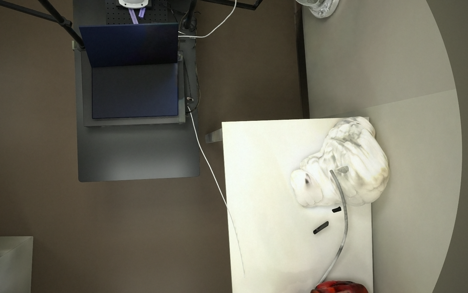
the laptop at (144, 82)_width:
0.40 meters
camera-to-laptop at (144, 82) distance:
1.68 meters
